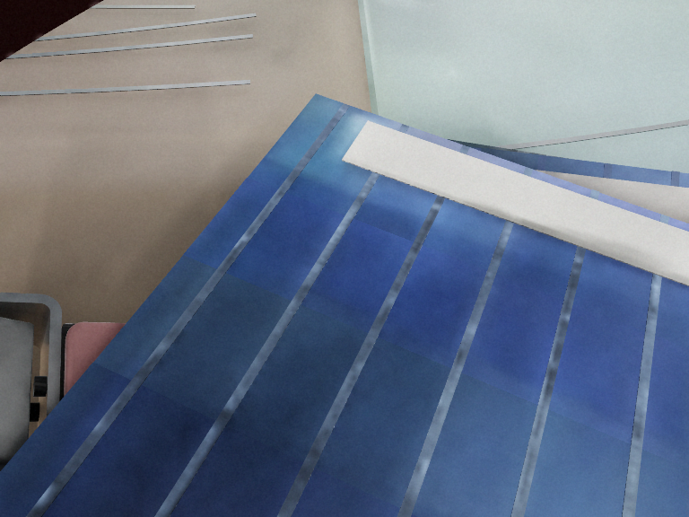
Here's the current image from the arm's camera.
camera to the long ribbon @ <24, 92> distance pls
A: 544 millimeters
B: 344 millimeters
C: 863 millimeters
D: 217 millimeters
D
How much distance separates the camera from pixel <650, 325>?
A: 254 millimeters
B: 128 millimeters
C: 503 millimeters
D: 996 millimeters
B
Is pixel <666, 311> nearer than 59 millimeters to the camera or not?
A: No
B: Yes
A
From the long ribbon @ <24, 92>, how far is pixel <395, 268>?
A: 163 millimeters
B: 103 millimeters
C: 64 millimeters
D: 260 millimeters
A
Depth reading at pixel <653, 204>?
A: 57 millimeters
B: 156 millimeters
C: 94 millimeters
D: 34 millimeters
B
